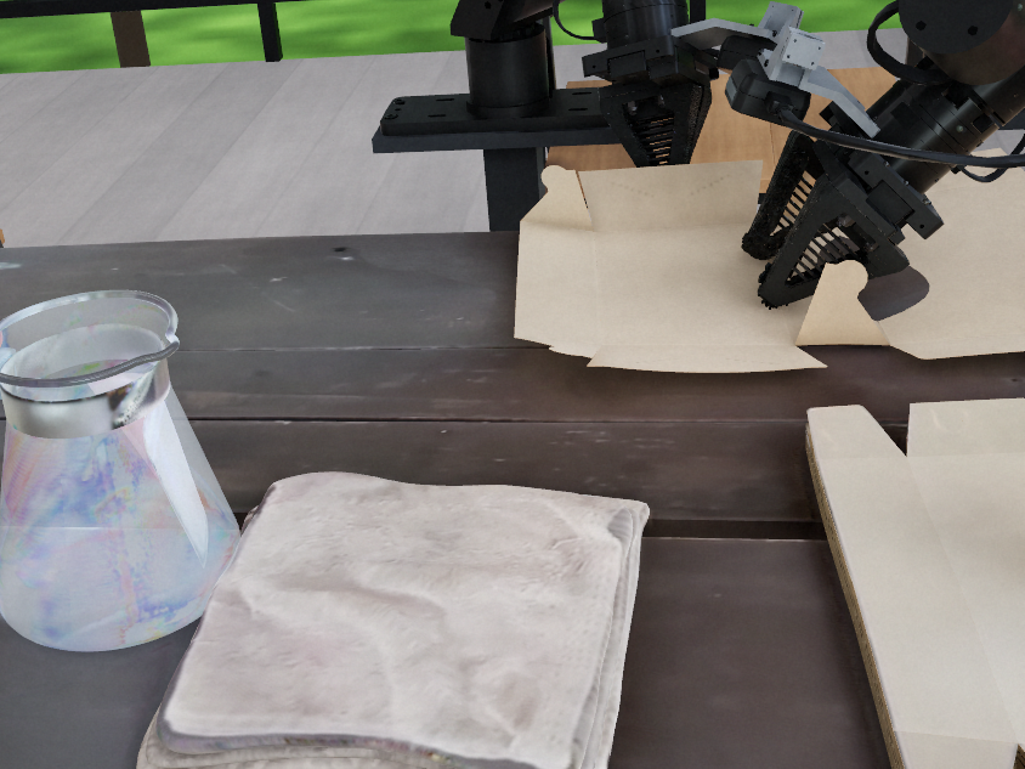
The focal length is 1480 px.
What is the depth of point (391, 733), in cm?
55.2
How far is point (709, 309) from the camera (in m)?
0.86
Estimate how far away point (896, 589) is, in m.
0.59
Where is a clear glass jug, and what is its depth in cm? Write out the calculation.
Location: (90, 482)
Edges: (23, 308), (123, 648)
Size in the image = √((123 − 23)² + (648 − 308)²) = 354 px
Physical size ≈ 15.5 cm
Distance = focal length × physical size / size in the image = 1480 × 15.5 / 354 = 64.8 cm
